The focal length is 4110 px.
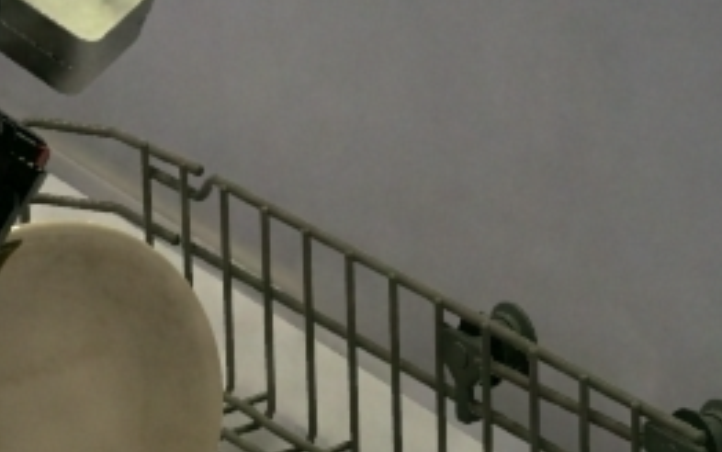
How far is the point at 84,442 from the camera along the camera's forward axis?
135.0 centimetres

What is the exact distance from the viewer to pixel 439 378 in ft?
4.958

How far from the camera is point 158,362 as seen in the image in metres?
1.354

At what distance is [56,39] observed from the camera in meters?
1.170

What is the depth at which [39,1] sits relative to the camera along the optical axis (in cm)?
117.0

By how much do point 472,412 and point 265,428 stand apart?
0.127 meters

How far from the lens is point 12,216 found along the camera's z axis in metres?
1.180

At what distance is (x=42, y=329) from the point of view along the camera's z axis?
132.6 cm

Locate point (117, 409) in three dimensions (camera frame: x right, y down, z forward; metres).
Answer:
(-0.080, 0.060, 1.354)

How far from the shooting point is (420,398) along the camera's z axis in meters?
1.690

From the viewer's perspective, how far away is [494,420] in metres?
1.491

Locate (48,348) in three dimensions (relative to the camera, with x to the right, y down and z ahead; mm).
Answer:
(-101, 40, 1330)

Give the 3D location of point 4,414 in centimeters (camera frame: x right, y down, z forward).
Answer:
(-11.6, 6.1, 132.8)
